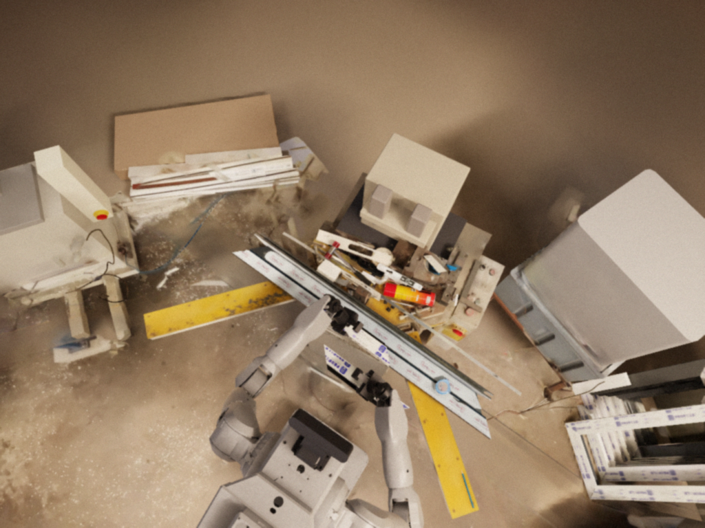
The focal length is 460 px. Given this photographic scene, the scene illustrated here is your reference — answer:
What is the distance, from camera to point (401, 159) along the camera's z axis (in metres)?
1.961

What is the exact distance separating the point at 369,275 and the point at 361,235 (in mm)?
224

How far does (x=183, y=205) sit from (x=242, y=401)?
2.205 m

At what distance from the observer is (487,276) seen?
7.534 feet

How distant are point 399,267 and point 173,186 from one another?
6.287 feet

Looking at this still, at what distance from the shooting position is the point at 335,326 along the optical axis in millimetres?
1942

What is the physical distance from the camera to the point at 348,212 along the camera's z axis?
92.09 inches

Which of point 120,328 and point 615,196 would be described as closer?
point 615,196

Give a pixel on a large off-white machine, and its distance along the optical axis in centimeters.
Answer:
[49, 256], 260.4 centimeters

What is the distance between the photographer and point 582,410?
112.87 inches

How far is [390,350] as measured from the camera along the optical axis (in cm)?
206.4

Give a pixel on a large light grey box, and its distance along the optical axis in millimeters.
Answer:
(600,300), 1984 millimeters

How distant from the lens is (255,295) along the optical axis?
2164 mm

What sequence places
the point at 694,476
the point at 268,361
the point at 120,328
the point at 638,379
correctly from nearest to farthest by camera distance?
the point at 268,361 < the point at 694,476 < the point at 638,379 < the point at 120,328

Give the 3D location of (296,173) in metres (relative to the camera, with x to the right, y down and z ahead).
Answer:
(-0.405, -0.654, 3.332)

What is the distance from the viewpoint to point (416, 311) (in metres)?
2.111

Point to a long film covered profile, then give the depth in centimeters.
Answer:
(314, 284), 216.4 centimeters

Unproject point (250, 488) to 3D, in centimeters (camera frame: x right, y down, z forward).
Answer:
(-24.9, 54.9, 112.5)

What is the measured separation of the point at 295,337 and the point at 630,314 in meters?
1.356

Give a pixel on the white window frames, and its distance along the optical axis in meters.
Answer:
(616, 427), 2.571 meters

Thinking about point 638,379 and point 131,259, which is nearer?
point 638,379
